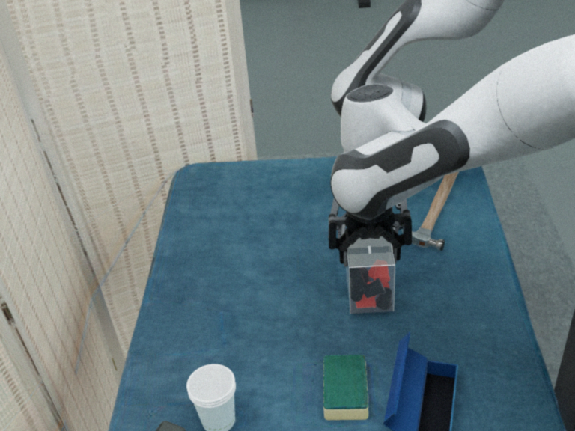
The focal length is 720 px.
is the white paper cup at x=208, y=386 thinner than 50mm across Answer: No.
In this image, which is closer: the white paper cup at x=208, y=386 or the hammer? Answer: white paper cup
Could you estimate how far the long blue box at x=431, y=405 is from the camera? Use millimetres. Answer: 1124
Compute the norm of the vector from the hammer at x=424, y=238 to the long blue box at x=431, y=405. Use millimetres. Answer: 389
